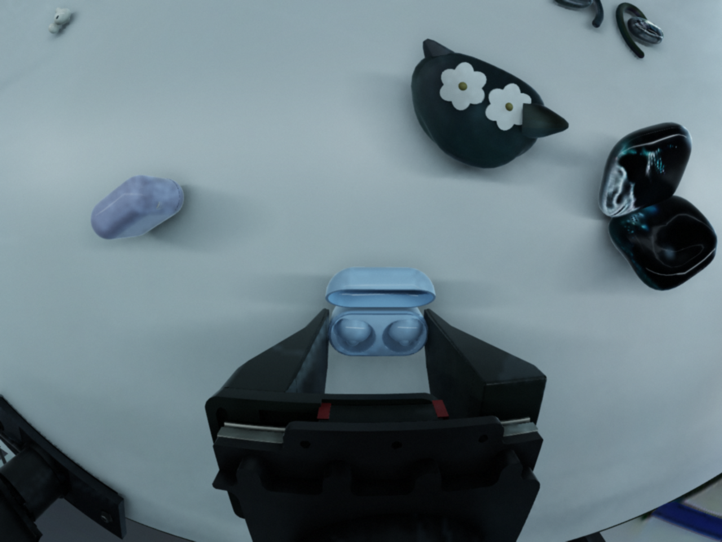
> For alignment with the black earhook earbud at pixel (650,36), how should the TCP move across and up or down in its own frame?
right 7.9 inches, up 8.0 inches
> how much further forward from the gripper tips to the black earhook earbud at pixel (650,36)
0.4 inches
